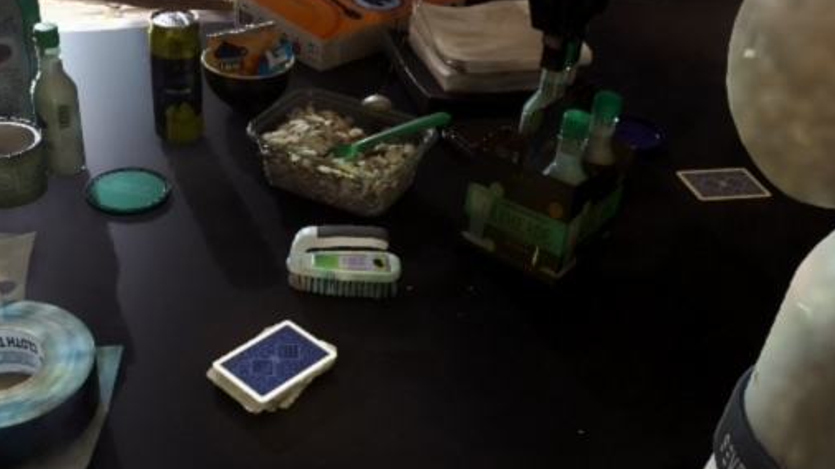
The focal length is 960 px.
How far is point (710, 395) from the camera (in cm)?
82.3
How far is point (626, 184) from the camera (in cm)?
110.2
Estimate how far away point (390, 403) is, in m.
0.800
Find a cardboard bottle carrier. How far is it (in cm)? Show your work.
Location: (510, 218)
Edges: (506, 126), (587, 258)
Apparent size = sqrt((587 - 506)^2 + (258 - 126)^2) = 155 px
True size: about 15.5 cm
Depth = focal length * true size / apparent size = 960 * 15.5 / 155 = 96.0 cm
